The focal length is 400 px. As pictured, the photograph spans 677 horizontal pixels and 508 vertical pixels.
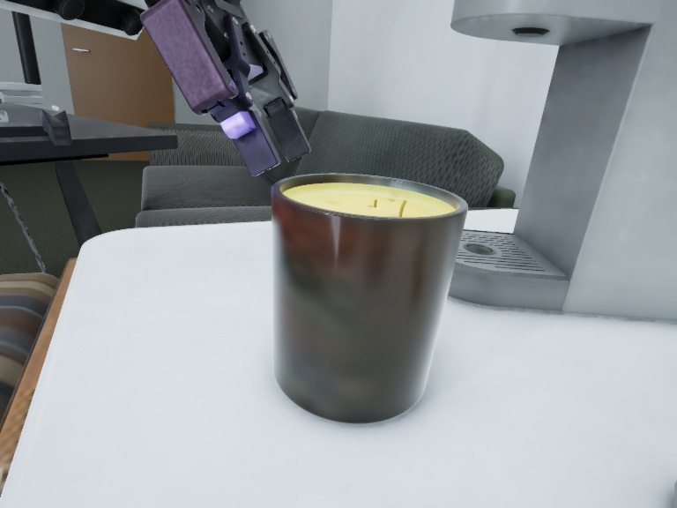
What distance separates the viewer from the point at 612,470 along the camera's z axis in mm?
175

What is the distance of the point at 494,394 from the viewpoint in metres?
0.215

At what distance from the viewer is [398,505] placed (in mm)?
151

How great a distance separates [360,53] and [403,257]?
1567 mm

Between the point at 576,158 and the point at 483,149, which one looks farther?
the point at 483,149

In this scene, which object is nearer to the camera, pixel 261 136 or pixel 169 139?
pixel 261 136

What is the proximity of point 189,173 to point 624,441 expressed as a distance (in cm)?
181.1

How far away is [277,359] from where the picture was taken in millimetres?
198

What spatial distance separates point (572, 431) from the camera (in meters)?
0.194

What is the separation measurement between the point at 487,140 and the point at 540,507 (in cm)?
96.7

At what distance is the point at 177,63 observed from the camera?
0.732 feet

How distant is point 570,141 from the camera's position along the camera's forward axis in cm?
31.1

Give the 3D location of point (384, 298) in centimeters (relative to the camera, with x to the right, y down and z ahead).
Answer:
(1.8, 1.8, 15.9)

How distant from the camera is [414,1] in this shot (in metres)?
1.196

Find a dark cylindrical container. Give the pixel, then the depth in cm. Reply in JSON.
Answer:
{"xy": [371, 299], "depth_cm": 15.8}

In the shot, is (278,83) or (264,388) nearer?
(264,388)

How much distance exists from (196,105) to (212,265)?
0.475 feet

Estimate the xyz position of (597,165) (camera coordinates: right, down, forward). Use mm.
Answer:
(179, -61, 276)
